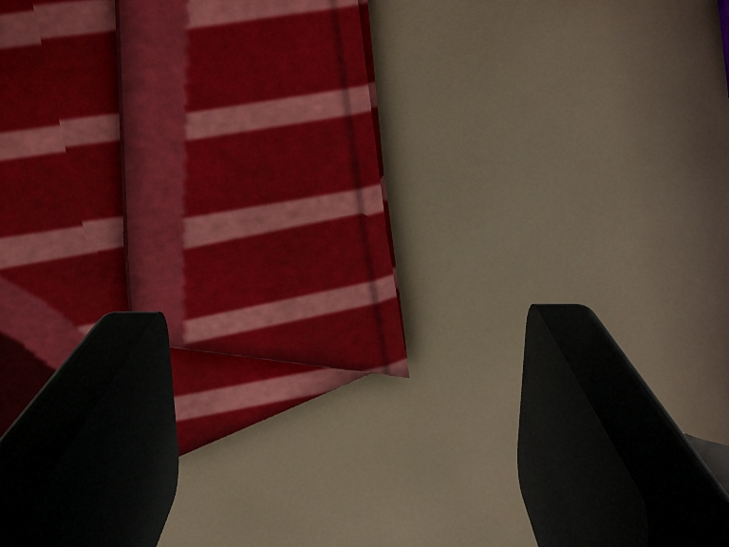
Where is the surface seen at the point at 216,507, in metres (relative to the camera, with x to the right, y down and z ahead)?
(-0.044, 0.070, 0.241)

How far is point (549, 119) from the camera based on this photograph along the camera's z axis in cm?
21.8

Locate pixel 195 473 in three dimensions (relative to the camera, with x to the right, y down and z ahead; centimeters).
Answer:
(-5.0, 5.9, 23.6)

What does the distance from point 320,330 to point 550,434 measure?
0.15 metres

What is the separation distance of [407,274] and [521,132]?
50mm

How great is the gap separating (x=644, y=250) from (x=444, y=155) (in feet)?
0.22

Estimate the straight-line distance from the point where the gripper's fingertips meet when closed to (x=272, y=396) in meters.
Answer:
0.14

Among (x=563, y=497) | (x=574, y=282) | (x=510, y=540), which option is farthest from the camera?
(x=510, y=540)

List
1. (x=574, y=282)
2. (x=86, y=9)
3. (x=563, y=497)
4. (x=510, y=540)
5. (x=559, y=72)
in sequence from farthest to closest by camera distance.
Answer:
1. (x=510, y=540)
2. (x=574, y=282)
3. (x=559, y=72)
4. (x=86, y=9)
5. (x=563, y=497)

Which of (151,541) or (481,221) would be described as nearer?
(151,541)

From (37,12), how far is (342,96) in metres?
0.07

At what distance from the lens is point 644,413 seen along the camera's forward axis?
0.06 meters

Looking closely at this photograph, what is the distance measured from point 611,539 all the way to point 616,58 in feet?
0.60

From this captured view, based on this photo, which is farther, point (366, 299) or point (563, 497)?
point (366, 299)

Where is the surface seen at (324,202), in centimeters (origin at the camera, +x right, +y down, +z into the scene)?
(-1.0, -1.8, 20.6)

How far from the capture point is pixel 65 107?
7.61 inches

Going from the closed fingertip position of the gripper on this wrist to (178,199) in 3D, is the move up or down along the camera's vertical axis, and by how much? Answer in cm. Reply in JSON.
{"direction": "up", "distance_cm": 3.0}

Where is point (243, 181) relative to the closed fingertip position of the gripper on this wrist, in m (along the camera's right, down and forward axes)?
(-0.029, -0.035, 0.113)

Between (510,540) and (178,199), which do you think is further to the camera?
(510,540)

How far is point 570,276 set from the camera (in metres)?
0.23

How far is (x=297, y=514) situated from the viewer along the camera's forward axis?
0.807 feet

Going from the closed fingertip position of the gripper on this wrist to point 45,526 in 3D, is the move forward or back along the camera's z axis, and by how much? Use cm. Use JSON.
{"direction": "back", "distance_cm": 3.6}

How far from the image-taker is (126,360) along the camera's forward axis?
0.230ft

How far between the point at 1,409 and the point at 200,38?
112 mm

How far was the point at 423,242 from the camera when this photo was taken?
0.22 meters

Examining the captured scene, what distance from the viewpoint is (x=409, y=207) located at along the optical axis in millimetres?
220

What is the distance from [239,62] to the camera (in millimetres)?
192
